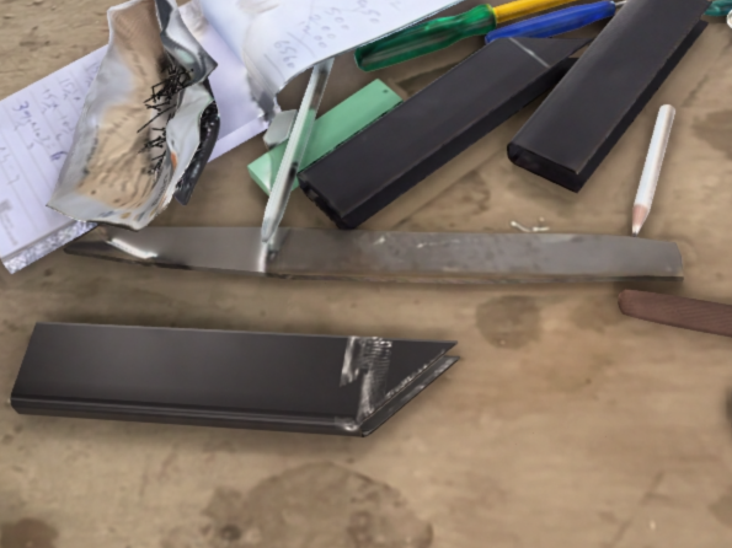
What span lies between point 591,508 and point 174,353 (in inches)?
7.48

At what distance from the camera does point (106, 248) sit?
0.506 m

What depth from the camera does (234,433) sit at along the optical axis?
446 mm

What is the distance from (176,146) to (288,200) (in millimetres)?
69

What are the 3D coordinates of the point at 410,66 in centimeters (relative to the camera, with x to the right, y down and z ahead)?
(2.4, -11.1, 55.2)

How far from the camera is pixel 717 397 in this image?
42.3 cm

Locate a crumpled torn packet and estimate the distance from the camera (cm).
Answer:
(160, 62), 53.8 cm

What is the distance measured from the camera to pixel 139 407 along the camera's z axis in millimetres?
442

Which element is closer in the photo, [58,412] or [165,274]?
[58,412]

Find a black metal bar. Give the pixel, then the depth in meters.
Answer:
(324,386), 0.433 meters

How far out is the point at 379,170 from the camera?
1.625 feet

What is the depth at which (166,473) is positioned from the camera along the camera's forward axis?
0.440 meters

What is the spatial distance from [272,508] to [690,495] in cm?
16.8

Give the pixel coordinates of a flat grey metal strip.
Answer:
(164, 242)

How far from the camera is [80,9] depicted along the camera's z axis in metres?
0.619

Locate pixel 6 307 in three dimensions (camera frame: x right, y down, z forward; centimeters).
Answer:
(-17.7, 1.7, 50.2)

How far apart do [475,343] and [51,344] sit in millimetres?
193

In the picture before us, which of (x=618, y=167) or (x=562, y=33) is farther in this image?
(x=562, y=33)

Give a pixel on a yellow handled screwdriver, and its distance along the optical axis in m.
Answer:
(422, 37), 0.542 m

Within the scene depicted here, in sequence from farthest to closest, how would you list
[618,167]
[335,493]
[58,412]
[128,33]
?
[128,33] → [618,167] → [58,412] → [335,493]

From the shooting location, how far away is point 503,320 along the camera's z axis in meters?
0.458
